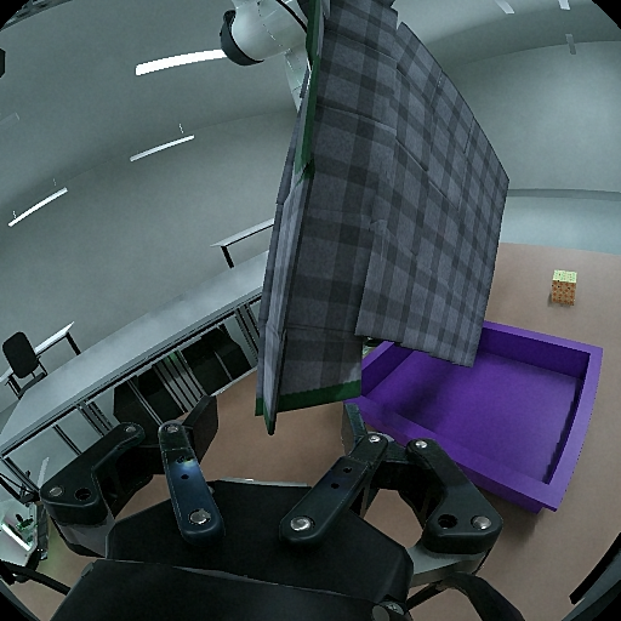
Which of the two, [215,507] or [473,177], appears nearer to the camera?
[215,507]

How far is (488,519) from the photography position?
5.4 cm

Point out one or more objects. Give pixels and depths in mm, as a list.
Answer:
- beige puzzle cube (562, 279): 477 mm

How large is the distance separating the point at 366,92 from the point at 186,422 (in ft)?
0.827

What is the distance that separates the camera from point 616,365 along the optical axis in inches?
11.52

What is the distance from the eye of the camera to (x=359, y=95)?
0.178 m

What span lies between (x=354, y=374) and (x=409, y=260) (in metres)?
0.104

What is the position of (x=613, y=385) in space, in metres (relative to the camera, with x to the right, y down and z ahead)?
(0.493, 0.122, 0.272)

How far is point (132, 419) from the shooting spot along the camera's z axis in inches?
46.59

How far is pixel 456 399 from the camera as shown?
0.411 meters

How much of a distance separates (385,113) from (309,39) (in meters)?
0.092

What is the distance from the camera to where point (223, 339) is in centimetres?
149.5

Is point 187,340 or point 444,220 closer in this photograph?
point 444,220

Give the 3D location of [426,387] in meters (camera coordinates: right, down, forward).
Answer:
(0.201, 0.134, 0.462)

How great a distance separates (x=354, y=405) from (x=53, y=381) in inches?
74.82

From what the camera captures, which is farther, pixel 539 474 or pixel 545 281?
pixel 545 281

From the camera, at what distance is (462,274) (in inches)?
11.67

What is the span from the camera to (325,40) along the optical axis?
161mm
